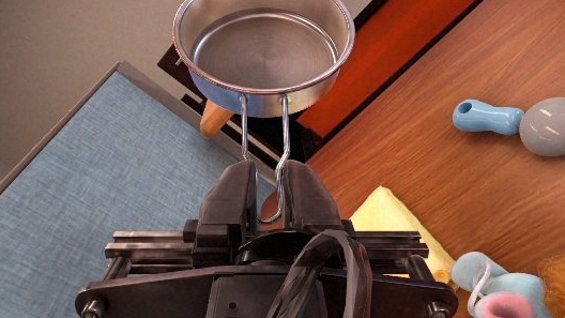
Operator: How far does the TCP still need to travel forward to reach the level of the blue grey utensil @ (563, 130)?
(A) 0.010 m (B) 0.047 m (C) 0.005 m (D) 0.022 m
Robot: (B)
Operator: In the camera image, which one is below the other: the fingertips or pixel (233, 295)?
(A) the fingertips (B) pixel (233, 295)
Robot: (B)
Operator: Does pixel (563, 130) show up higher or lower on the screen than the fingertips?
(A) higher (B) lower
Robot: (A)
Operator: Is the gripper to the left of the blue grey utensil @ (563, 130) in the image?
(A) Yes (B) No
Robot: (A)
